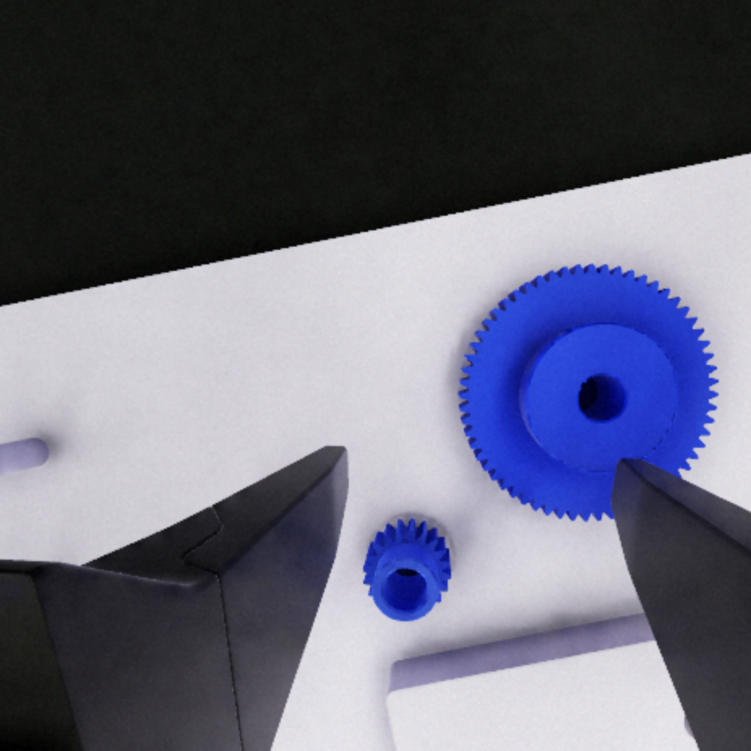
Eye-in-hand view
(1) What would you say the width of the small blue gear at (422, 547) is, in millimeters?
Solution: ~22mm
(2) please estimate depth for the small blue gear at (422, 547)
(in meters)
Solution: ~0.136m
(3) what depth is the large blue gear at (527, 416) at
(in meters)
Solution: ~0.124m
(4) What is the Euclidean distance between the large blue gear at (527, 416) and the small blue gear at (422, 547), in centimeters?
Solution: ~4.2cm
